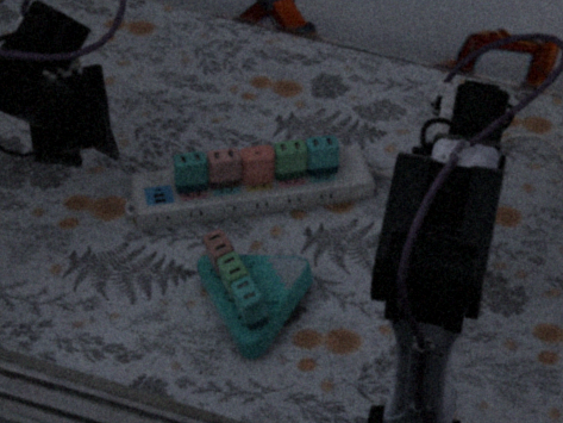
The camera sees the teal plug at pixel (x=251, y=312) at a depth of 149 centimeters.
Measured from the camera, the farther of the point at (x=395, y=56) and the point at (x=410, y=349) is the point at (x=395, y=56).
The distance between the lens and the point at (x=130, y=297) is 160 centimeters.
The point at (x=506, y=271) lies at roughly 163 centimeters from the camera.
